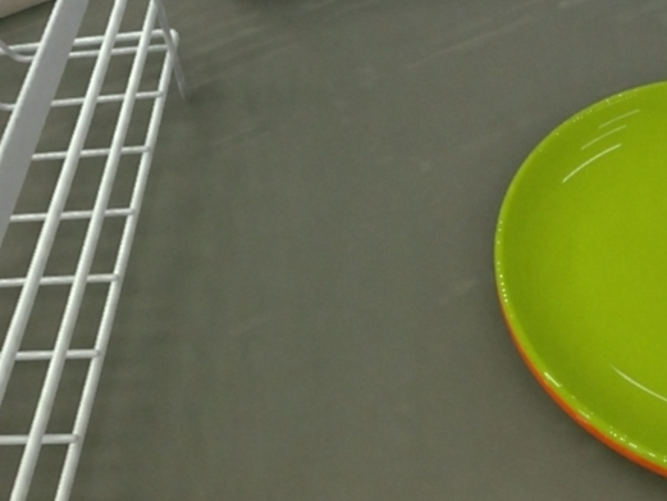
lens-to-point at <534, 363> distance (centimetres): 23.1
nearest to cam (the point at <332, 214>|the point at <28, 94>): point at <28, 94>
the point at <419, 367> camera range (centimetres): 26.5
the point at <155, 121> depth from viewpoint (centimetres): 32.2
camera depth of the point at <88, 144> (centimetres): 36.0
distance from camera to the point at <190, 332> (centimetres): 29.2
3D dist the point at <419, 367> to the point at <155, 121> (centimetres): 15.2
